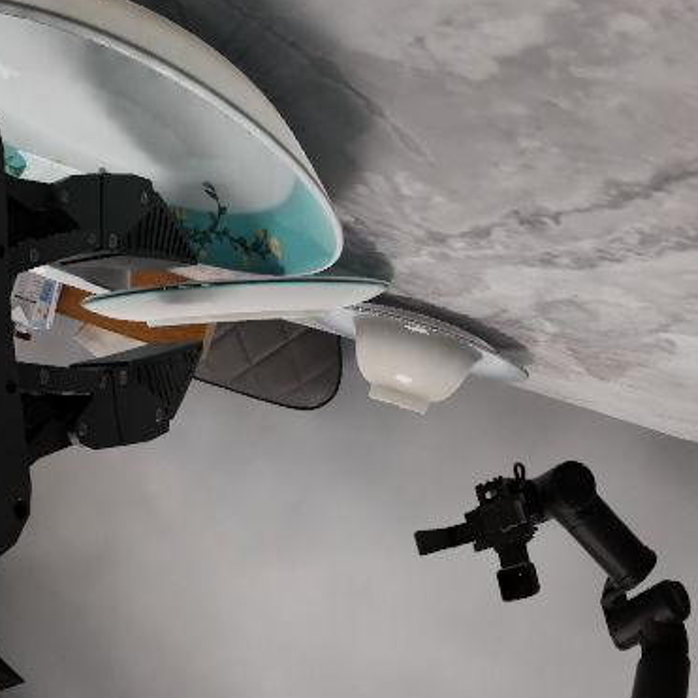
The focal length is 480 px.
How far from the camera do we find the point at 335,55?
10.2 cm

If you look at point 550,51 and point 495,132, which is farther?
point 495,132

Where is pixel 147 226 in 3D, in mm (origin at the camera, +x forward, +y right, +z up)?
(155, -70, 44)

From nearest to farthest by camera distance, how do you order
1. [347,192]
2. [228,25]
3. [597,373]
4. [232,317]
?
[228,25] < [347,192] < [232,317] < [597,373]

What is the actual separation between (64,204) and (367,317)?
0.288 meters

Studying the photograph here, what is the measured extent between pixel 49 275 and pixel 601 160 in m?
0.392

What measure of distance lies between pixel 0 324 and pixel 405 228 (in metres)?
0.167

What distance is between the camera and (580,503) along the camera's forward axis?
2.001ft

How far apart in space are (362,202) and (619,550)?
26.35 inches

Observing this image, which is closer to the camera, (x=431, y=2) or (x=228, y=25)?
(x=431, y=2)

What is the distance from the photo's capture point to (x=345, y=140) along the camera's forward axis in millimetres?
144

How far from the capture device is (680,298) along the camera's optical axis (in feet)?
0.524

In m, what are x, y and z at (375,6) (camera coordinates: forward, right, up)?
(0.082, 0.006, 0.071)

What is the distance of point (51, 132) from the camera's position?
174 millimetres

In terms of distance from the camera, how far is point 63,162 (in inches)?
7.90

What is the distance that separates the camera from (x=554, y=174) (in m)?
0.122

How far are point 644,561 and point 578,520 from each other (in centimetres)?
13.2

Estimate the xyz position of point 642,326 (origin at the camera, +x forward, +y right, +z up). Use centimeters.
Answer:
(20.7, 14.5, 1.3)

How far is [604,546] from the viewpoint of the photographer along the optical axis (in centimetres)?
60.3

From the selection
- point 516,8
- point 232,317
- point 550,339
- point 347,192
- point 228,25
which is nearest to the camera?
point 516,8

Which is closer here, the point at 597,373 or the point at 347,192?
the point at 347,192

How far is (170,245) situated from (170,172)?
0.050 m

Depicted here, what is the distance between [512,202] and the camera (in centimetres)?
14.7
